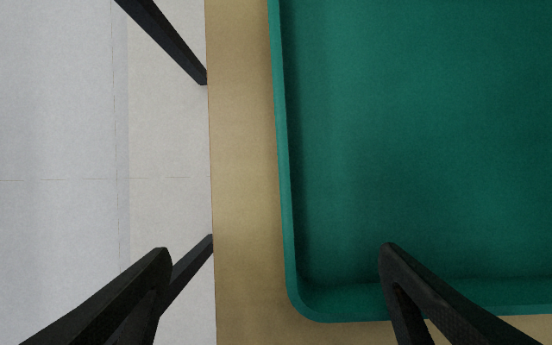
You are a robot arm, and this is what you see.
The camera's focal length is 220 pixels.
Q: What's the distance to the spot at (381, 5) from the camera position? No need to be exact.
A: 12 centimeters.
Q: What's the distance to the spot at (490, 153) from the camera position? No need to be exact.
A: 12 centimeters.
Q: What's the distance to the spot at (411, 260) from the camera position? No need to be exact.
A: 8 centimeters.
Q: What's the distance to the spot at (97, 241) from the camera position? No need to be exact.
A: 90 centimeters.
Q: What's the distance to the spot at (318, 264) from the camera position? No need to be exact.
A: 12 centimeters.
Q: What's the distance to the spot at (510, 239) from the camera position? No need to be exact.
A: 12 centimeters.
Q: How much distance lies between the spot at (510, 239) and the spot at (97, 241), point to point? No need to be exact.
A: 117 centimeters.
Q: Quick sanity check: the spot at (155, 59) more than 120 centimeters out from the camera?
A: Nope.
